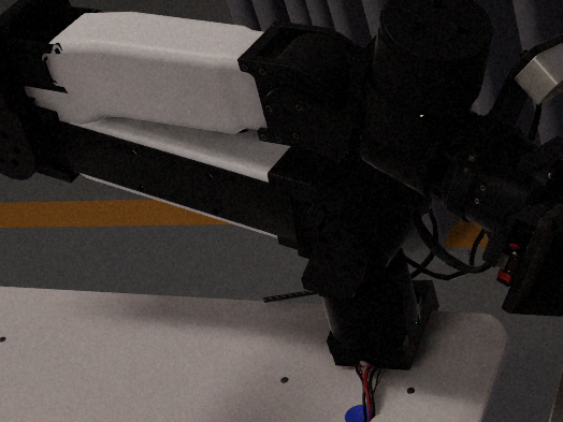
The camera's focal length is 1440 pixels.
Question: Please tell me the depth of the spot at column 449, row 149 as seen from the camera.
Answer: I'd say 0.805 m.

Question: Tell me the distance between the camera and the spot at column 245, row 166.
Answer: Depth: 0.913 m.

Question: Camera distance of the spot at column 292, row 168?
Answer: Its depth is about 0.902 m.

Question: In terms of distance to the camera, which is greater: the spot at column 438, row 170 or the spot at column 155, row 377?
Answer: Probably the spot at column 155, row 377.

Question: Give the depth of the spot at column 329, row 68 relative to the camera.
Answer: The spot at column 329, row 68 sits about 0.838 m away.

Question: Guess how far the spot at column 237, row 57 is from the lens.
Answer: Approximately 0.862 m.

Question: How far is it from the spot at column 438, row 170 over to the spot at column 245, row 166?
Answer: Around 0.147 m.

